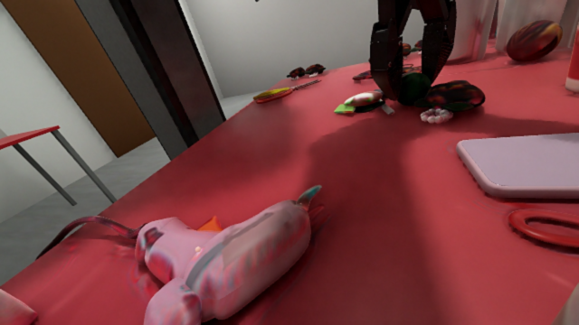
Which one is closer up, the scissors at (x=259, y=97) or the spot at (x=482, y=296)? The closer one is the spot at (x=482, y=296).
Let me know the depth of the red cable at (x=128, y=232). Its depth is about 17.6 centimeters.
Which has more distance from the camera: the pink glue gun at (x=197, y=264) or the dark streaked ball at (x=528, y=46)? The dark streaked ball is more distant.
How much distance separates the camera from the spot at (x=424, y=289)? It's roughly 10.3 centimeters from the lens.
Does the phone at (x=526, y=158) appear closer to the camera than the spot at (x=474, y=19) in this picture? Yes.
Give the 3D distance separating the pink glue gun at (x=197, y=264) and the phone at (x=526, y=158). They're about 23.0 centimeters apart.
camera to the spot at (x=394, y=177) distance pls The spot at (x=394, y=177) sits about 17.8 centimeters away.
